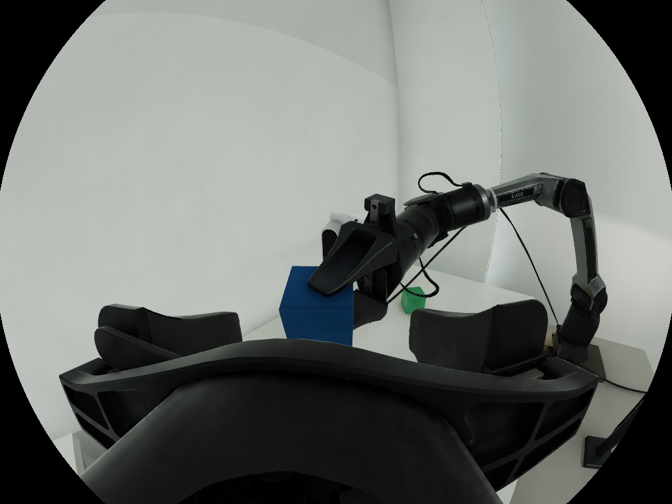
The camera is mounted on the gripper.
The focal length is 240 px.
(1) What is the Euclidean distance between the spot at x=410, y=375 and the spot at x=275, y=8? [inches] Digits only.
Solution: 26.7
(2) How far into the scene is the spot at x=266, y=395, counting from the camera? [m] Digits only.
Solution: 0.020
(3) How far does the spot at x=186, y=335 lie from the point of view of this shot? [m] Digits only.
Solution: 0.068
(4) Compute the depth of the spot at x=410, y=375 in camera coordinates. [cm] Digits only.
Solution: 2.6
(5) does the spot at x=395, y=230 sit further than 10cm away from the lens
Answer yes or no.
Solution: Yes
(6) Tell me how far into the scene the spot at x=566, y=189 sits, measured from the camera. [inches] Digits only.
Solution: 8.6
